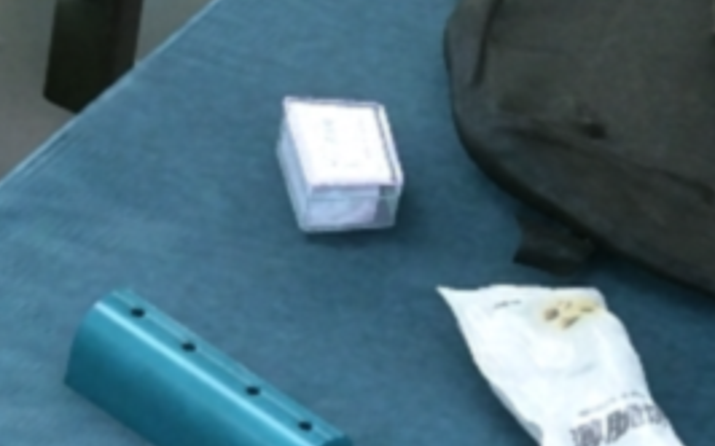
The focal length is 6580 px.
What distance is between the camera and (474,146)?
13.014 feet

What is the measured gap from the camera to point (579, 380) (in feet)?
12.395

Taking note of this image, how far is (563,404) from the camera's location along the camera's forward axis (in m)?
3.764

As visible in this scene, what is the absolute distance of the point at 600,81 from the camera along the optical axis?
4.037 m

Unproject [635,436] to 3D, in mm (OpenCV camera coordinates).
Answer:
(158, 122, 3749)

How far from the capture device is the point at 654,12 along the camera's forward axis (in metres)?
4.092

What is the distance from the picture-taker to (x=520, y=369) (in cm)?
379.5

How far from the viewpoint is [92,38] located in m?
5.293

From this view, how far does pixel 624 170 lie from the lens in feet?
12.965

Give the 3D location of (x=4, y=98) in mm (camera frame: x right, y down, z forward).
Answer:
(-287, -101, 5343)
